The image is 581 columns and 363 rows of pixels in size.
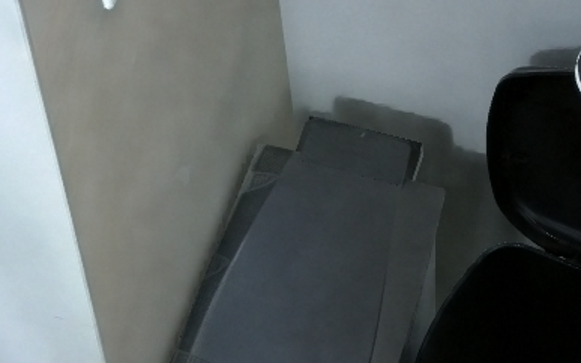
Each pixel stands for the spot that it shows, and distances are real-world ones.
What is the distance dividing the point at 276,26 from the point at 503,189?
31.6cm

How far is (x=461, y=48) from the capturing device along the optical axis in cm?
438.3

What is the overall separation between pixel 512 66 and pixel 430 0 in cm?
13.0

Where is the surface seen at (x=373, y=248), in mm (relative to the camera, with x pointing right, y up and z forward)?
(92, -74, 4375)

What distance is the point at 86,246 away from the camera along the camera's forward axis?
12.910ft

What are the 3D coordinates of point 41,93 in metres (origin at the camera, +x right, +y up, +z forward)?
(-0.234, 0.082, 3.679)

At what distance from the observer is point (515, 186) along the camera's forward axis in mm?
4425

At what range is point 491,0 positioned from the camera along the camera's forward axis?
14.058ft

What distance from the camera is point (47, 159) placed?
3775 mm

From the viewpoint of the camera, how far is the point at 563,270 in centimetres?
442.0

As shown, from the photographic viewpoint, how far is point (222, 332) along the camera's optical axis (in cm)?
433.7

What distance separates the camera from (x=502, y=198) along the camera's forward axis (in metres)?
4.429

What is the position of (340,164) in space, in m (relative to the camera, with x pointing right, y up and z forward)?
(0.056, 0.019, 4.425)

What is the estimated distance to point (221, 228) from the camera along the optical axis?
4427mm

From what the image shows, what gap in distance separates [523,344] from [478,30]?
0.436m
